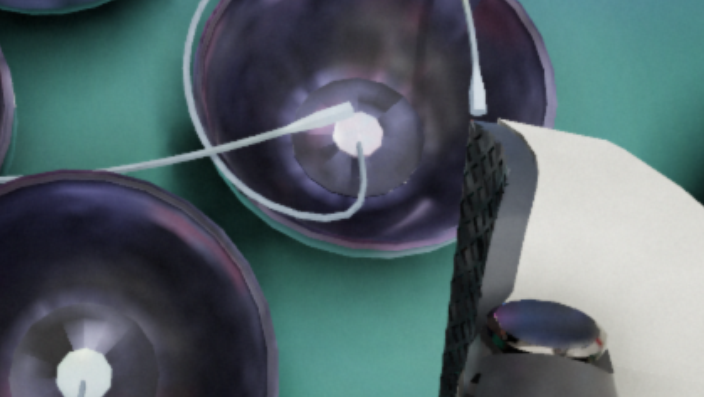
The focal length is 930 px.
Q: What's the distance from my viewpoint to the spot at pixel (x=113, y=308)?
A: 200 millimeters
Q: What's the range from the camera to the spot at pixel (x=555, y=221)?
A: 76 millimeters
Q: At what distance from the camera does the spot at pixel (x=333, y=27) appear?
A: 232 millimeters
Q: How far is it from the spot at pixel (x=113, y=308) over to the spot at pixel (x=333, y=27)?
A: 88 millimeters
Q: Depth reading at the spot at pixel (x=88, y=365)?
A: 194 millimeters
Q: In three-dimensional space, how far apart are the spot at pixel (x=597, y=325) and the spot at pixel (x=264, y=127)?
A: 163 millimeters
